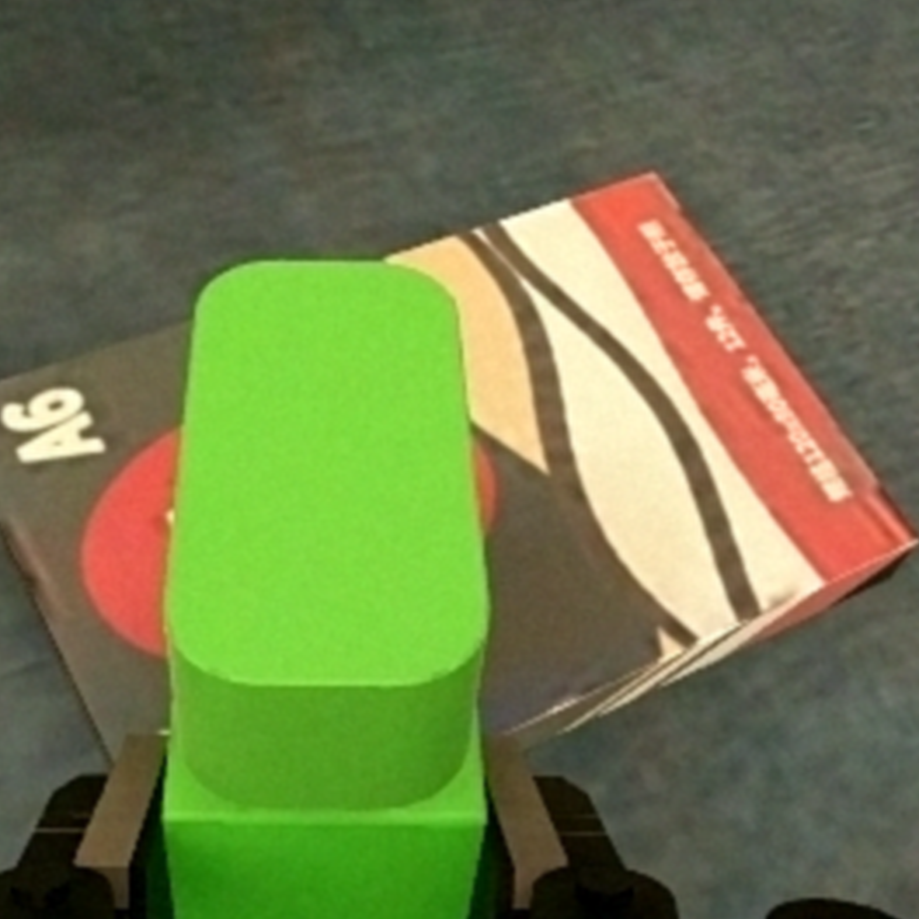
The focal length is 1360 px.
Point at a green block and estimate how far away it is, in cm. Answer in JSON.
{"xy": [287, 690], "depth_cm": 11.5}
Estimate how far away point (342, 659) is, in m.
0.116
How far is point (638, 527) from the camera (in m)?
0.247
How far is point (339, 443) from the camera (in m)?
0.135
